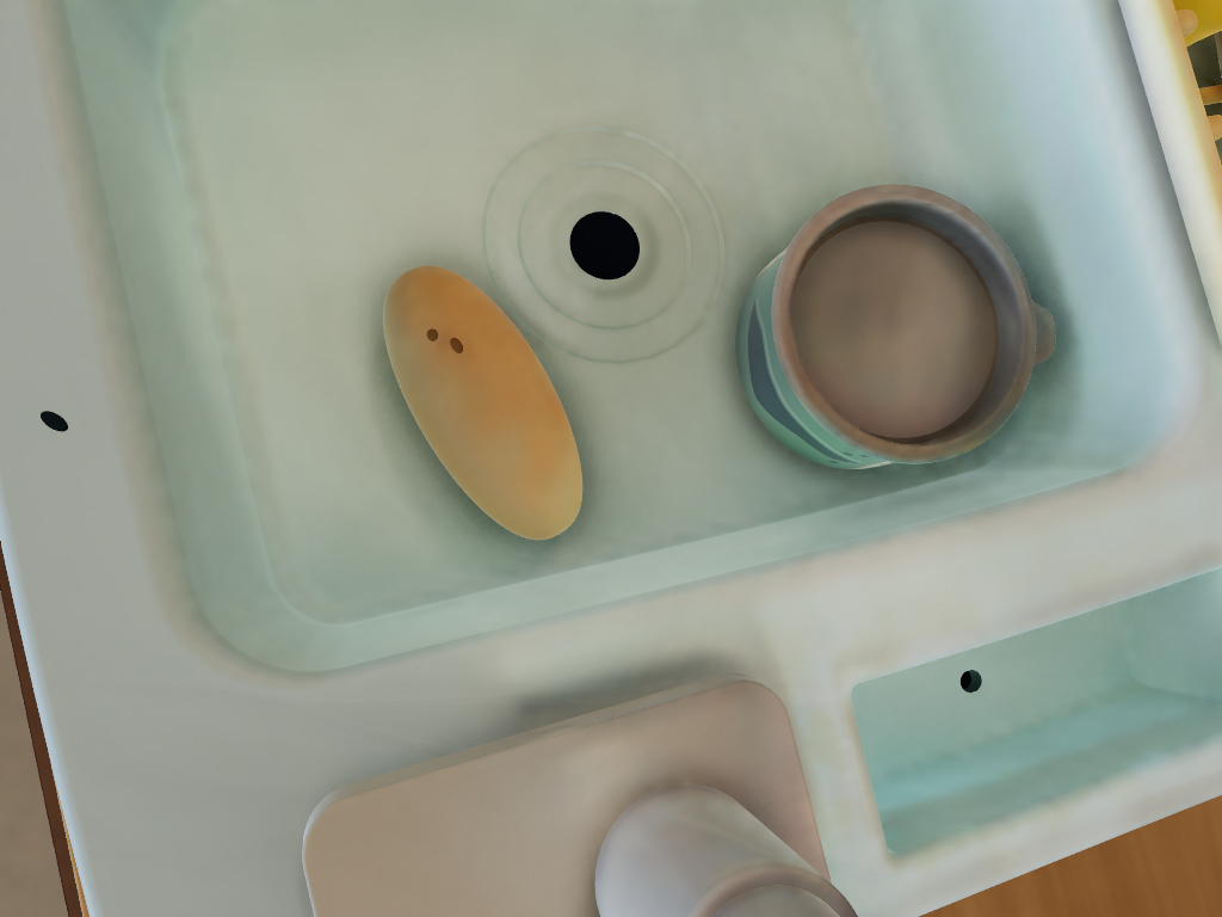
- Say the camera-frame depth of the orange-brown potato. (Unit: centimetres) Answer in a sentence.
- The orange-brown potato has a depth from the camera of 20.2 cm.
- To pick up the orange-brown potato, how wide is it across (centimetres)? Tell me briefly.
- Measured across, the orange-brown potato comes to 3.0 cm.
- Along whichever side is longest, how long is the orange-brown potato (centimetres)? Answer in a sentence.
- Taking its longest dimension, the orange-brown potato measures about 6.6 cm.
